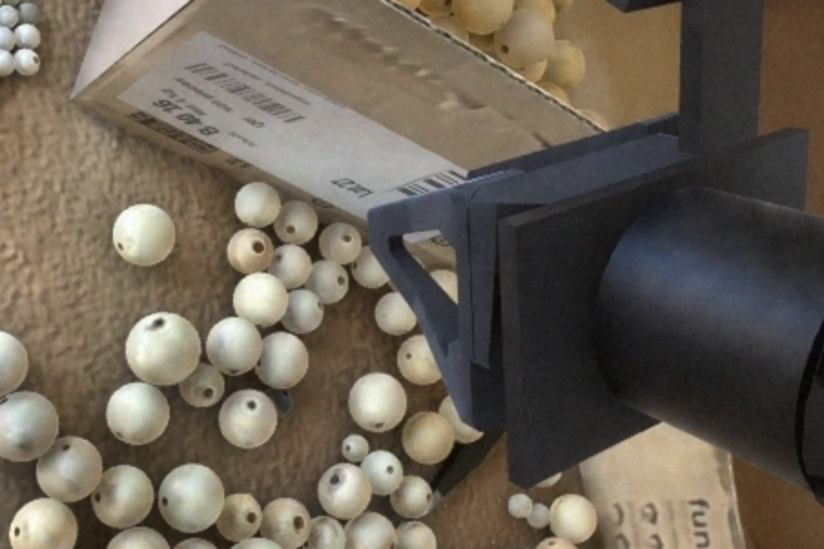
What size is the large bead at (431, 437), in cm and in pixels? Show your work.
True span ≈ 2.4 cm
Edge pixels: (401, 437), (453, 437)
Apparent span = 453 − 401 = 52 px
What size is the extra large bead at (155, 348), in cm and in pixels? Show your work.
True span ≈ 2.9 cm
Edge pixels: (125, 348), (200, 348)
Apparent span = 200 − 125 = 75 px
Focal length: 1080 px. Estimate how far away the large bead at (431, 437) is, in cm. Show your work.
Distance = focal length × true span / apparent span = 1080 × 2.4 / 52 = 49.8 cm
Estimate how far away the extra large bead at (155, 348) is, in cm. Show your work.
Distance = focal length × true span / apparent span = 1080 × 2.9 / 75 = 41.8 cm
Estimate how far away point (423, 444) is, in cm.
50.0
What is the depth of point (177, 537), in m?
0.44
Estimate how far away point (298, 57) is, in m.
0.38
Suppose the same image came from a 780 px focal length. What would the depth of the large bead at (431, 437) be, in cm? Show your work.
Distance = focal length × true span / apparent span = 780 × 2.4 / 52 = 36.0 cm
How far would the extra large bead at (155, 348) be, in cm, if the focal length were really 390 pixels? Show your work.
Distance = focal length × true span / apparent span = 390 × 2.9 / 75 = 15.1 cm
